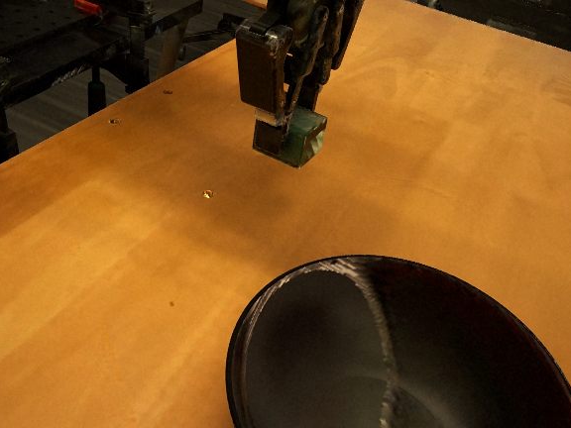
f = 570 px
The surface at (370, 44) lies at roughly 78.8 cm from the camera.
The surface at (502, 160) lies at roughly 59.3 cm from the camera.
The surface at (426, 28) lies at roughly 88.1 cm from the camera.
The surface at (296, 222) lies at roughly 45.6 cm from the camera.
The surface at (376, 59) lies at roughly 74.7 cm from the camera.
